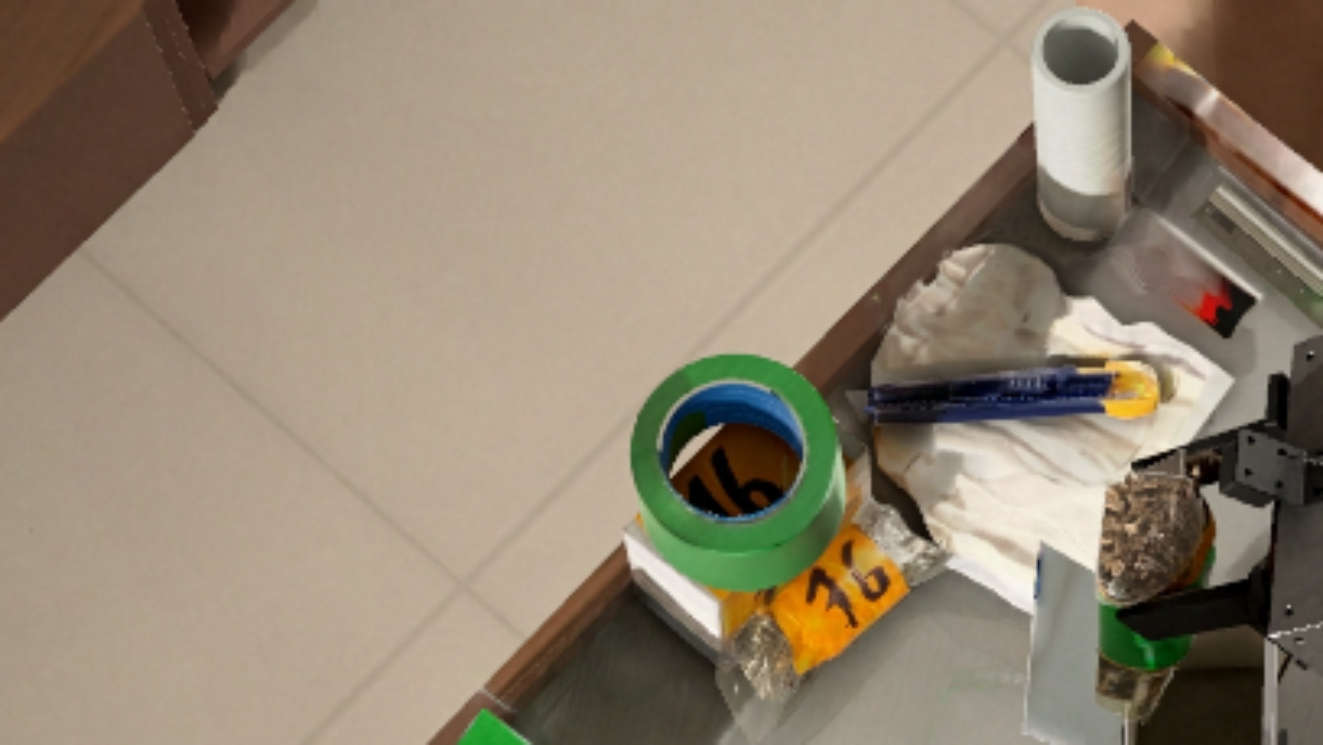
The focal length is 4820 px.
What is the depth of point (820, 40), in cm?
371.2
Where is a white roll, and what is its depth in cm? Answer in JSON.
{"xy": [1084, 47], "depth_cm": 244.5}
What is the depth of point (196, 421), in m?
3.616
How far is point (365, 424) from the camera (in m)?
3.614
